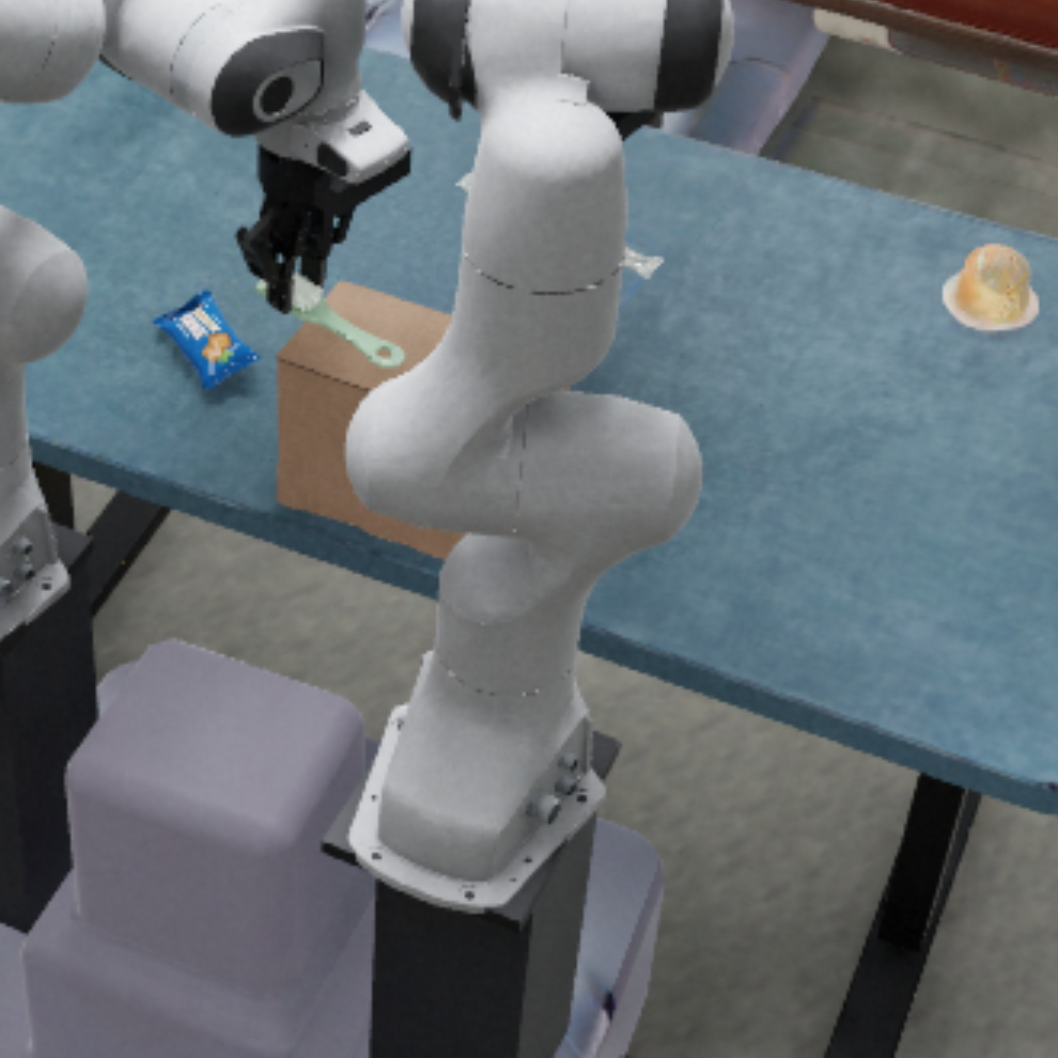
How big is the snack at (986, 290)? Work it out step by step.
Real span ≈ 8.7 cm
Endpoints: (944, 301), (1028, 280)
Span in pixels = √((1028 − 944)² + (301 − 280)²) = 87 px
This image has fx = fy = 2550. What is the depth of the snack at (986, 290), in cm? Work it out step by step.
Depth = focal length × real span ÷ span in pixels = 2550 × 8.7 ÷ 87 = 255.0 cm
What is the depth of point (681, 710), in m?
3.128
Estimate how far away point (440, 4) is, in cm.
166.0
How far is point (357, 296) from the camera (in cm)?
226.3
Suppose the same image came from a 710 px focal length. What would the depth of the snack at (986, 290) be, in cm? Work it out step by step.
Depth = focal length × real span ÷ span in pixels = 710 × 8.7 ÷ 87 = 71.0 cm
